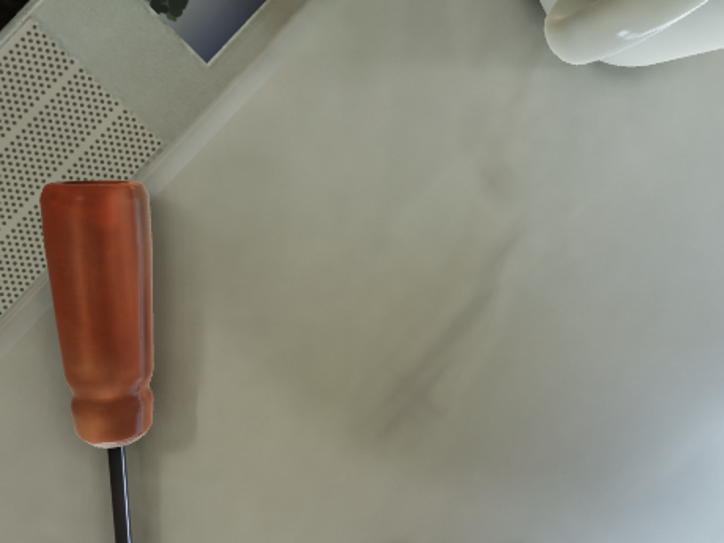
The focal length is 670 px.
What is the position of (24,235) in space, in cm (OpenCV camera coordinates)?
(-19.2, -2.0, 37.8)

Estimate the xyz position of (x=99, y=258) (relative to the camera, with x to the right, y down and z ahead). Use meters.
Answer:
(-0.078, -0.004, 0.198)

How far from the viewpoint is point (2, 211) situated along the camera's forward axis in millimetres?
373

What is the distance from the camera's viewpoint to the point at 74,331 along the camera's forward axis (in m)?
0.203

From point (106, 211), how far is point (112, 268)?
0.017m

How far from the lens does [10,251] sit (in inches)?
14.82

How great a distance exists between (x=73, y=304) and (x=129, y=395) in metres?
0.035

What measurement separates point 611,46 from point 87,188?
0.151 m

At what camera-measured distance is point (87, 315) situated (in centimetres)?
20.1

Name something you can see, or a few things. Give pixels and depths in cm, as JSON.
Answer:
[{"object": "red screwdriver", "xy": [92, 340], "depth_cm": 20.3}]

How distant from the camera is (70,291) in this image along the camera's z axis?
200 mm

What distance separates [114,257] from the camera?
0.657 feet

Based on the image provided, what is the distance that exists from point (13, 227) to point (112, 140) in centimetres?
7.4

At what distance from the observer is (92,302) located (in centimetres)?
20.0

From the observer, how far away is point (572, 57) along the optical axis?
19.7 cm
